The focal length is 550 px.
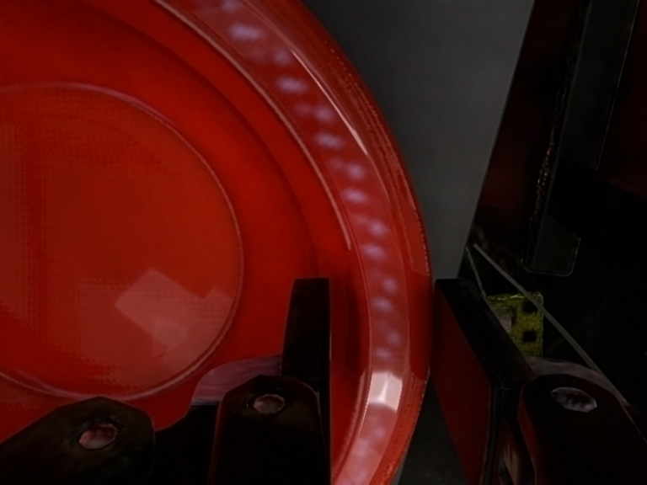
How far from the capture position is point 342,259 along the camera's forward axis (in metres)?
0.102

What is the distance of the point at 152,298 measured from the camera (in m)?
0.157

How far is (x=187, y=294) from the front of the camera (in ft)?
0.516

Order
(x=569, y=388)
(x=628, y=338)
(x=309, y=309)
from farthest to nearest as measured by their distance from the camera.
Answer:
(x=628, y=338), (x=309, y=309), (x=569, y=388)

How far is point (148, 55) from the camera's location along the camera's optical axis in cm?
11.0

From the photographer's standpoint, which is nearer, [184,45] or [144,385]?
[184,45]

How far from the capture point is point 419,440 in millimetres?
1057

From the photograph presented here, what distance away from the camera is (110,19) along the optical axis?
0.335ft

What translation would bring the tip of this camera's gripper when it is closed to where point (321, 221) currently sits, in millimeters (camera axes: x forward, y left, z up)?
(-7, 12, 20)

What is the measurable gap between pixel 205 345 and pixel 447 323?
0.089 m

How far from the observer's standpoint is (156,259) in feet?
0.503

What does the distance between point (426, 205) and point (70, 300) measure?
10.4 cm

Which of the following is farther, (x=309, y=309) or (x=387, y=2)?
(x=387, y=2)

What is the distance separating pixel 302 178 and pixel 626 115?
2.970ft

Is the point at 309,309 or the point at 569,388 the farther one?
the point at 309,309

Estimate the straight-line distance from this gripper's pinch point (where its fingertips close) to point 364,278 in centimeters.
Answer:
1.6

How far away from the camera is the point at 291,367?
3.04 inches

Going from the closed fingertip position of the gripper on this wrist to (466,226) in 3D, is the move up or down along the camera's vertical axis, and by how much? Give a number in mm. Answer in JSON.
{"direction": "up", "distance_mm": 20}

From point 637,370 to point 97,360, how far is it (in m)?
1.072

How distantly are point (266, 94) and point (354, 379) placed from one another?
0.186ft

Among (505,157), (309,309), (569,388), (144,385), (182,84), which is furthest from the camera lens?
(505,157)

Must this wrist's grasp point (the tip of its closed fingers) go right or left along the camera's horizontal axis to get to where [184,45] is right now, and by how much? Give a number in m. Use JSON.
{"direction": "left", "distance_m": 0.035}

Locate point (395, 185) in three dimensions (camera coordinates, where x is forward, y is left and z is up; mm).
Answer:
(95, -12, 10)

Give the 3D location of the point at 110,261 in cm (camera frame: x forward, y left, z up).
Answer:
(15.3, 5.9, -0.5)

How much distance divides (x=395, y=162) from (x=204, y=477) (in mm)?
58

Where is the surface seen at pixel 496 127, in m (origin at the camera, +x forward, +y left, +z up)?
(0.143, -0.045, 0.030)

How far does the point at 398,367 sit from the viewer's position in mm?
106
